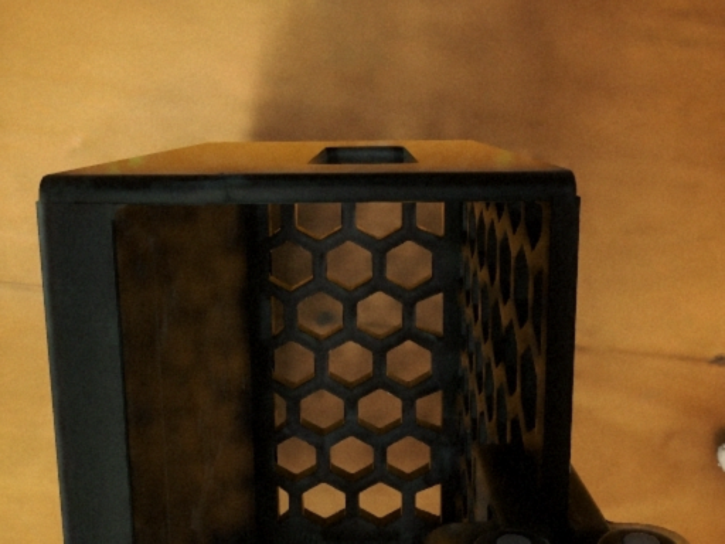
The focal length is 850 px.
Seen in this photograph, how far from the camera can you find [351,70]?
11.39 inches

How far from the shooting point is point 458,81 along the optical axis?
0.290 m

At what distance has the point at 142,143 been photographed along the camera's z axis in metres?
0.295

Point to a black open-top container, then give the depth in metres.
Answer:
(169,259), 0.155 metres

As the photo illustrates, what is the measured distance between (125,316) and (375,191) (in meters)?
0.042

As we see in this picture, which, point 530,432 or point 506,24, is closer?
point 530,432

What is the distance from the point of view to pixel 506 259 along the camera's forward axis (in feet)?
0.558

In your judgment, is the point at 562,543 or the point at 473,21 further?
the point at 473,21

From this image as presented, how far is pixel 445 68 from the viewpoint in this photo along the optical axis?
0.289m

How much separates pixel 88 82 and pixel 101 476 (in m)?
0.196

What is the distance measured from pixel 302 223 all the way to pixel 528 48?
9.8 cm

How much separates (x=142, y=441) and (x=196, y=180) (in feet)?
0.146

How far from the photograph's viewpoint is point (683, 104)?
29.0 centimetres

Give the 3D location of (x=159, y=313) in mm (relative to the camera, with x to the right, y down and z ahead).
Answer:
(-35, 7, 148)

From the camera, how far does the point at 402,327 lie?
0.255m

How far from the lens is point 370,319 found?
30.6 centimetres

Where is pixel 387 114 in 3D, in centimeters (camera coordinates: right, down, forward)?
(0.9, -5.4, 29.2)

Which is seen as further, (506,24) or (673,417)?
(673,417)
